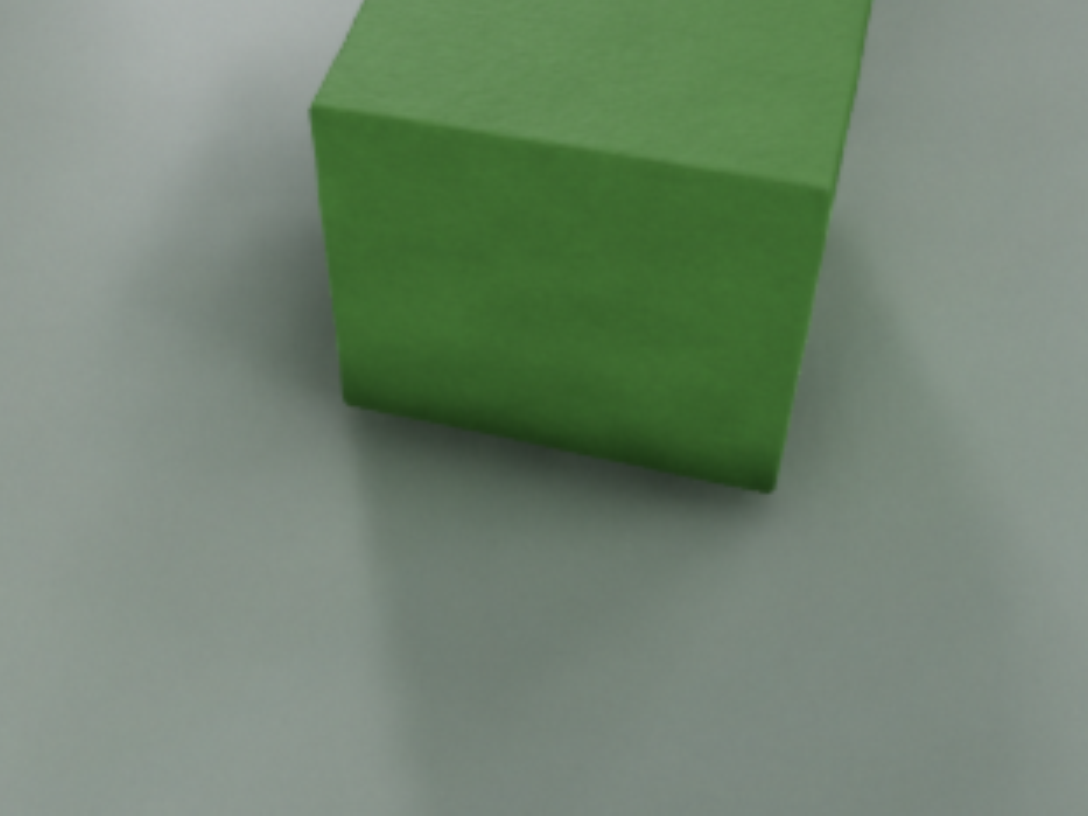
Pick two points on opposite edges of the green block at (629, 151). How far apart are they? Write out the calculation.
True span ≈ 3.4 cm
Opposite edges: (319, 89), (835, 193)
Apparent span = √((835 − 319)² + (193 − 89)²) = 526 px
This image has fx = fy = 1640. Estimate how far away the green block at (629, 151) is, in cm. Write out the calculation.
Distance = focal length × true span / apparent span = 1640 × 3.4 / 526 = 10.6 cm
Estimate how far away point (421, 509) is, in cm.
12.7
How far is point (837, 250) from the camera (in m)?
0.14
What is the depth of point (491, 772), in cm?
11.2
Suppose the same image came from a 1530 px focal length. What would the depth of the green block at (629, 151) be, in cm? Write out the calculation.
Distance = focal length × true span / apparent span = 1530 × 3.4 / 526 = 9.9 cm
